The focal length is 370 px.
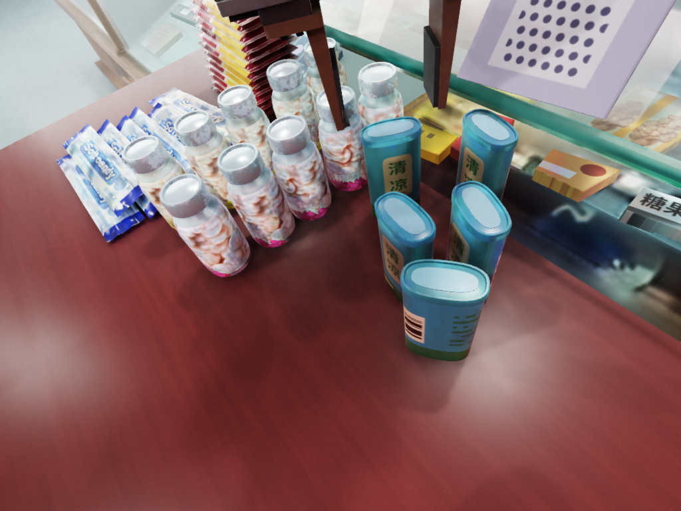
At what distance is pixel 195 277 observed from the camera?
298 millimetres

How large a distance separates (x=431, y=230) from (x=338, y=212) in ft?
0.437

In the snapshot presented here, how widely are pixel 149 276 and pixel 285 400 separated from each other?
0.162 metres

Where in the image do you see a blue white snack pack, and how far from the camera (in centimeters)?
(114, 169), 36.7 centimeters

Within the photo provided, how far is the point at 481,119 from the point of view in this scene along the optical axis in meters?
0.232

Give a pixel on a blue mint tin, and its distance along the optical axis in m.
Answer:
(436, 301), 0.168 m

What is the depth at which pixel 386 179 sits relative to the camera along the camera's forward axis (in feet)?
0.863

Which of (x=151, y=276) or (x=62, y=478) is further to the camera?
(x=151, y=276)

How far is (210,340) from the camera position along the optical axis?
26.2 centimetres

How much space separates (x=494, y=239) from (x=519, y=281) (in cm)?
8.3

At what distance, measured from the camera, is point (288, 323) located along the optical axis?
10.24 inches

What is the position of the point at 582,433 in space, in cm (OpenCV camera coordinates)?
(12.6, 9.3, 19.4)

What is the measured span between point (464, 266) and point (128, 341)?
243mm

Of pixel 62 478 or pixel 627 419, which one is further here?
pixel 62 478

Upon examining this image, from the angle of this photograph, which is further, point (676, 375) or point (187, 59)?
point (187, 59)

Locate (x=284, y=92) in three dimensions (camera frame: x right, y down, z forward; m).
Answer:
(-0.046, -0.134, 0.307)

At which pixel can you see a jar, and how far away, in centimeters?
(260, 209), 26.1 centimeters

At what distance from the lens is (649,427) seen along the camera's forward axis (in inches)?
7.50

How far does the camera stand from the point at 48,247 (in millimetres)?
349

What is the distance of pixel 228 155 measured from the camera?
0.249m
